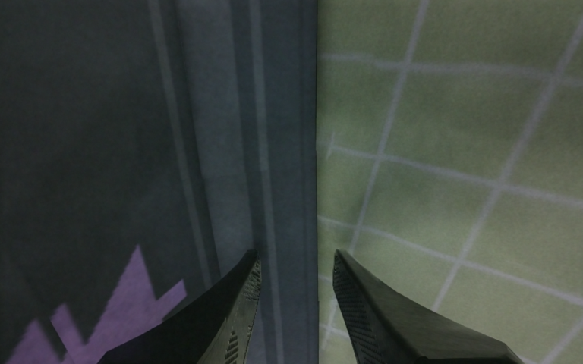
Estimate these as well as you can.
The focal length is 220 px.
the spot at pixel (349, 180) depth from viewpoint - 4.5 inches.
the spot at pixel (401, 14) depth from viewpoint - 3.4 inches.
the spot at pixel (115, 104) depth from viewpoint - 2.7 inches.
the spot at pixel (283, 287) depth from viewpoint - 5.1 inches.
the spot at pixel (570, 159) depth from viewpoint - 3.1 inches.
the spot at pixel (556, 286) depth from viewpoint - 3.6 inches.
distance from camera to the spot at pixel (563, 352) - 3.9 inches.
